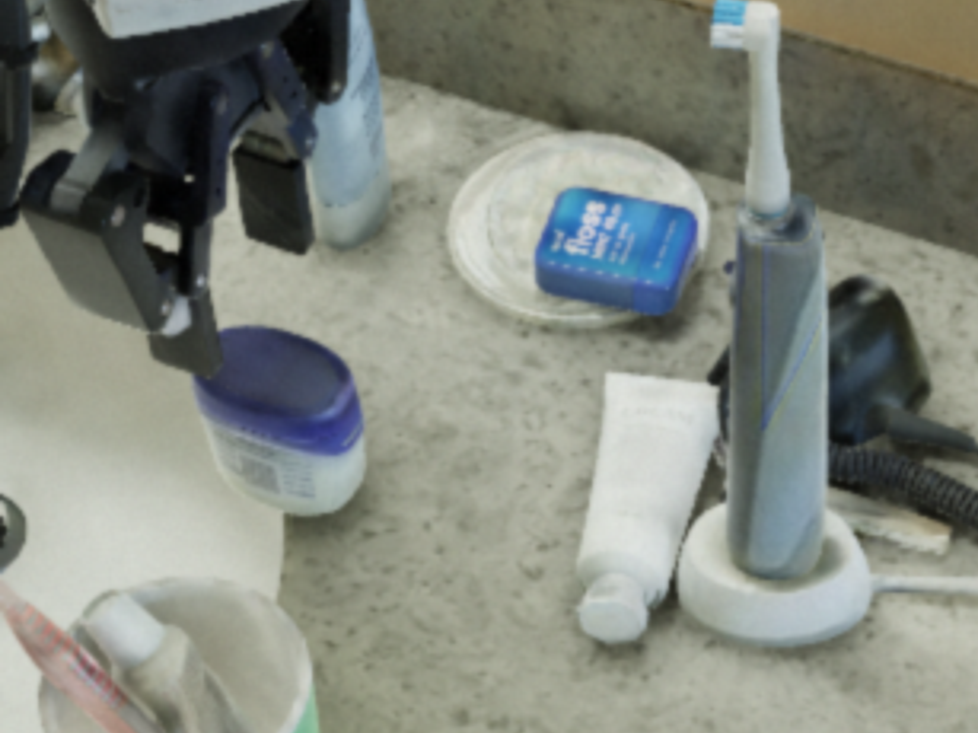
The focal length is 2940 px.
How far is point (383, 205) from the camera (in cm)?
105.8
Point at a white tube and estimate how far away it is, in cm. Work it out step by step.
Location: (648, 524)
Edges: (592, 482), (694, 498)
Apparent size = √((694 - 592)² + (498 - 482)²) = 103 px
True size ≈ 3.4 cm
Distance from the camera = focal length × true size / apparent size = 2940 × 3.4 / 103 = 97.0 cm
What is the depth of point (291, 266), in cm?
104.7
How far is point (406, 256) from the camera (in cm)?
105.1
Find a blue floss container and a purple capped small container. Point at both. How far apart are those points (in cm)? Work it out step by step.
Blue floss container: pixel (641, 272), depth ≈ 101.4 cm
Purple capped small container: pixel (278, 377), depth ≈ 94.0 cm
Gap in the image plane ≈ 11.9 cm
Depth gap = 101.4 - 94.0 = 7.4 cm
Total distance = √(gap in the image plane² + depth gap²) = √(11.9² + 7.4²) = 14.0 cm
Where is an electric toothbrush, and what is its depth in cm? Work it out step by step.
Location: (772, 466)
Edges: (730, 384), (828, 386)
Apparent size = √((828 - 730)² + (386 - 384)²) = 98 px
True size ≈ 2.9 cm
Distance from the camera = focal length × true size / apparent size = 2940 × 2.9 / 98 = 87.0 cm
